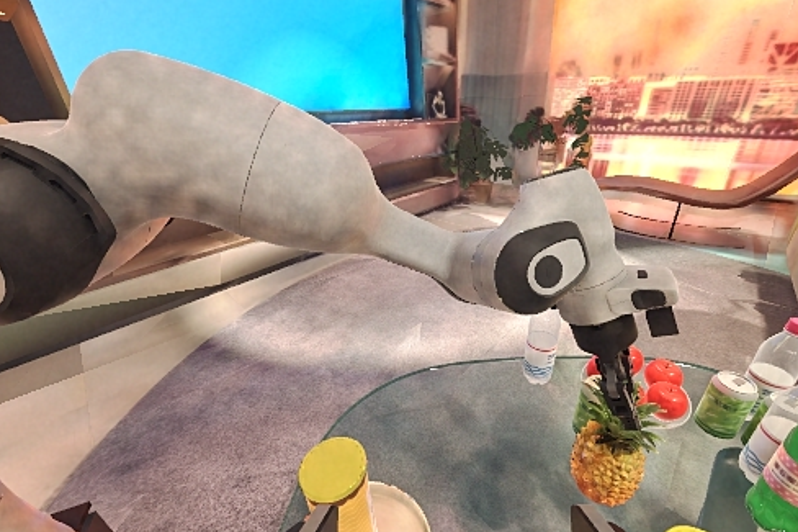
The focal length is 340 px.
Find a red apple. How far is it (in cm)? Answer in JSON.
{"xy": [661, 374], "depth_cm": 68.4}
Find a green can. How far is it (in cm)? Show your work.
Location: (717, 414)
Edge pixels: (711, 435), (741, 375)
Apparent size = sqrt((741 - 711)**2 + (435 - 375)**2) = 67 px
Actual size ~ 12.3 cm
Depth = focal length * actual size / apparent size = 340 * 12.3 / 67 = 62.4 cm
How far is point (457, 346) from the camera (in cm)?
149.8
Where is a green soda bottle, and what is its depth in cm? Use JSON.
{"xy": [792, 498], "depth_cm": 44.2}
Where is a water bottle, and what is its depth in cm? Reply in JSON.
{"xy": [538, 344], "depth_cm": 69.2}
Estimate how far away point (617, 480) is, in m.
0.469
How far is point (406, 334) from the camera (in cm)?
158.2
